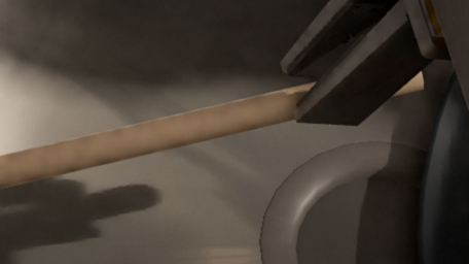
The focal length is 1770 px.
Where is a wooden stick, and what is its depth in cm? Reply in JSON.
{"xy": [87, 150], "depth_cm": 58.2}
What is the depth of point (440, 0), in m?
0.508
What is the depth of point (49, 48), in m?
0.704
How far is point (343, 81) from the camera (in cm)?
56.4
